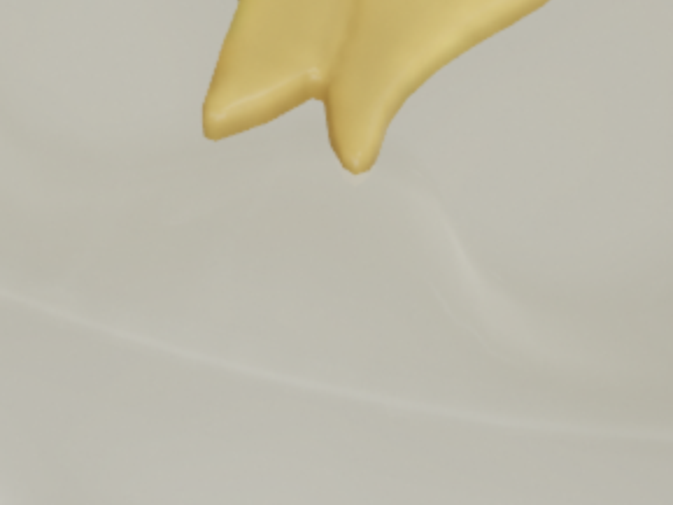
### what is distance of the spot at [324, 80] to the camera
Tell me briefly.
0.268 m or so.

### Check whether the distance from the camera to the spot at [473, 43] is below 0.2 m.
nope

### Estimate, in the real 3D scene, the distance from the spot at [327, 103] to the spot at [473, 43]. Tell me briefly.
Just about 0.017 m.

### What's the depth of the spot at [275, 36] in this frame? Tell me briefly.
Around 0.268 m.

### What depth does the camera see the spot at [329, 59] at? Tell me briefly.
About 0.268 m from the camera.

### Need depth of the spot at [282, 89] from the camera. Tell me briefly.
Roughly 0.267 m.

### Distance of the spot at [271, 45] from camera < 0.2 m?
nope

